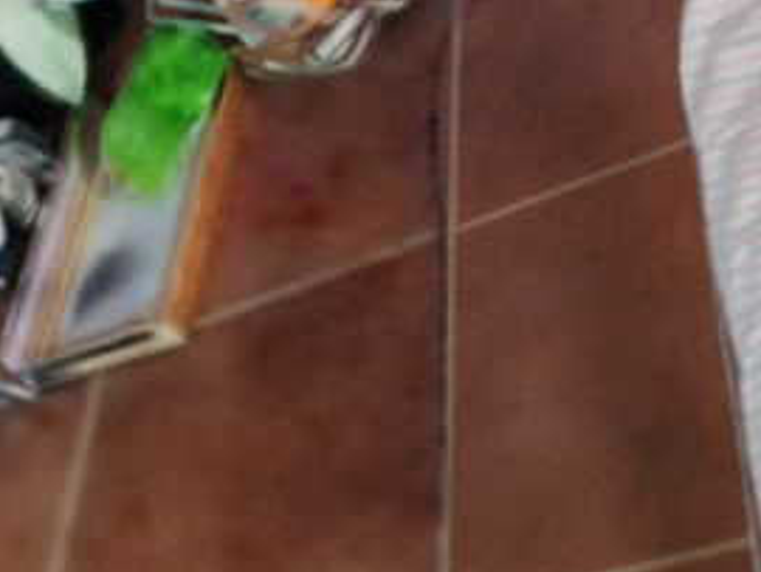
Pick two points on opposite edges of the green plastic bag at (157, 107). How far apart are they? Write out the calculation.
Actual size ≈ 12.4 cm
Edges: (121, 89), (191, 124)
Size in the image = √((191 - 121)² + (124 - 89)²) = 78 px
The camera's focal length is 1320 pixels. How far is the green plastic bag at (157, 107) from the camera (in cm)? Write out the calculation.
Depth = focal length · actual size / size in the image = 1320 · 12.4 / 78 = 209.8 cm
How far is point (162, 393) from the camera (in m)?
1.906
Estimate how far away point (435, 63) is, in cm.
203.7
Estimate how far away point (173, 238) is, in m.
2.111
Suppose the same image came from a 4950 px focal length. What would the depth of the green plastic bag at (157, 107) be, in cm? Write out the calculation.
Depth = focal length · actual size / size in the image = 4950 · 12.4 / 78 = 786.9 cm
